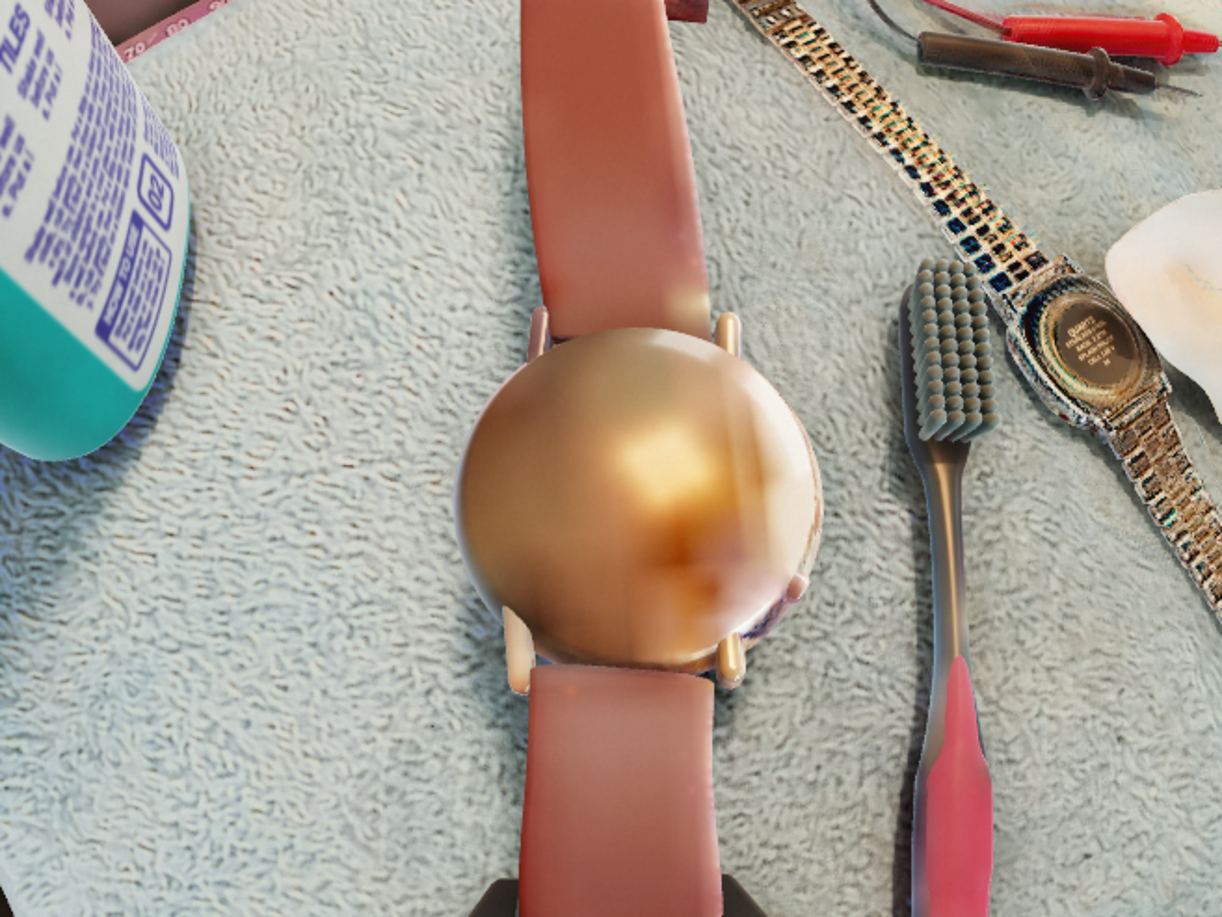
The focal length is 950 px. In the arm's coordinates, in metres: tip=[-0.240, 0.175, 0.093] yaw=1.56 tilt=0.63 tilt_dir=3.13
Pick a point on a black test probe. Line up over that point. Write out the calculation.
Black test probe: at (1010, 60)
Going straight down, the gripper lands at: (611, 894)
Offset right in the picture ≈ 0.075 m
Offset up in the picture ≈ 0.138 m
Picture right, in the arm's axes = (cos(yaw), sin(yaw)) = (cos(1.56), sin(1.56)) = (0.011, 1.000)
Picture up, in the arm's axes = (-sin(yaw), cos(yaw)) = (-1.000, 0.011)
Move = offset right × picture right + offset up × picture up = 0.075 × (0.011, 1.000) + 0.138 × (-1.000, 0.011) = (-0.137, 0.077) m
Target = tip + move = (-0.240, 0.175) + (-0.137, 0.077) = (-0.377, 0.252) m
Distance to move = √((-0.137)² + 0.077²) = 0.157 m
Lined up before the move (within 0.02 m)? 0.157 ≥ 0.02, so no
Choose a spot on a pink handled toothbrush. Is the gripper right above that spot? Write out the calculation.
Pink handled toothbrush: at (960, 869)
Going straight down, the gripper lands at: (611, 894)
Offset right in the picture ≈ 0.045 m
Offset up in the picture ≈ 0.002 m
Picture right, in the arm's axes = (cos(yaw), sin(yaw)) = (cos(1.56), sin(1.56)) = (0.011, 1.000)
Picture up, in the arm's axes = (-sin(yaw), cos(yaw)) = (-1.000, 0.011)
Move = offset right × picture right + offset up × picture up = 0.045 × (0.011, 1.000) + 0.002 × (-1.000, 0.011) = (-0.002, 0.045) m
Target = tip + move = (-0.240, 0.175) + (-0.002, 0.045) = (-0.242, 0.220) m
Distance to move = √((-0.002)² + 0.045²) = 0.045 m
Lined up (within 0.02 m)? 0.045 ≥ 0.02, so no
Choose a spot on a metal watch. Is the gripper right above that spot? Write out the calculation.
Metal watch: at (1083, 348)
Going straight down, the gripper lands at: (611, 894)
Offset right in the picture ≈ 0.075 m
Offset up in the picture ≈ 0.078 m
Picture right, in the arm's axes = (cos(yaw), sin(yaw)) = (cos(1.56), sin(1.56)) = (0.011, 1.000)
Picture up, in the arm's axes = (-sin(yaw), cos(yaw)) = (-1.000, 0.011)
Move = offset right × picture right + offset up × picture up = 0.075 × (0.011, 1.000) + 0.078 × (-1.000, 0.011) = (-0.077, 0.076) m
Target = tip + move = (-0.240, 0.175) + (-0.077, 0.076) = (-0.317, 0.251) m
Distance to move = √((-0.077)² + 0.076²) = 0.108 m
Lined up (within 0.02 m)? 0.108 ≥ 0.02, so no
